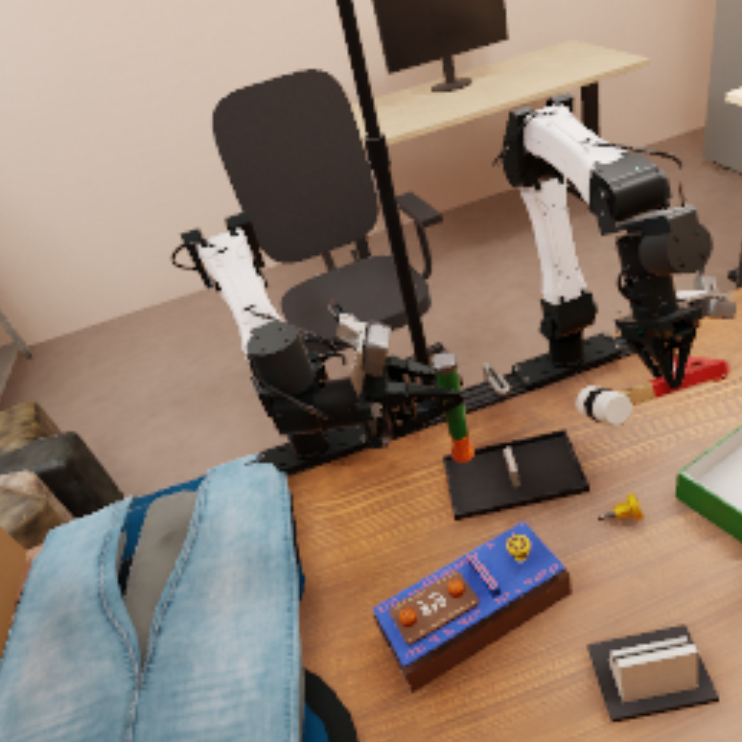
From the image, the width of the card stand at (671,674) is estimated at 0.12 meters.
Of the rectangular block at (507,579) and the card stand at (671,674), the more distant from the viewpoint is the rectangular block.
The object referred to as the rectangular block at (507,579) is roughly 0.23 meters long.
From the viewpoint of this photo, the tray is 1.00 meters away.
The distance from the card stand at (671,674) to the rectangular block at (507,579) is 0.21 meters.
